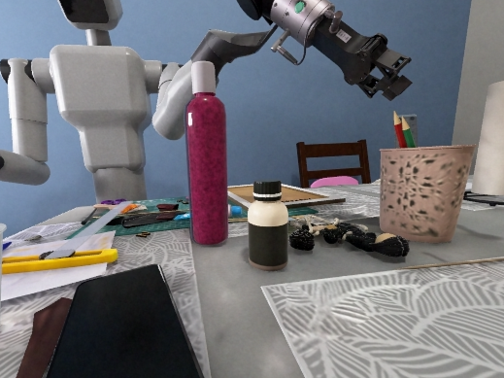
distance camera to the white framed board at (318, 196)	54.4 centimeters
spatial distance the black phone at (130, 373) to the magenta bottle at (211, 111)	23.9 centimeters
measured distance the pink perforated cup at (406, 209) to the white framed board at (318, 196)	27.3 centimeters
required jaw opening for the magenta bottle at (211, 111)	5.1 centimeters
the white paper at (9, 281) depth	21.9 centimeters
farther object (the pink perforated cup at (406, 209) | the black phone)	the pink perforated cup
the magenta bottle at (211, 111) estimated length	19.3 centimeters
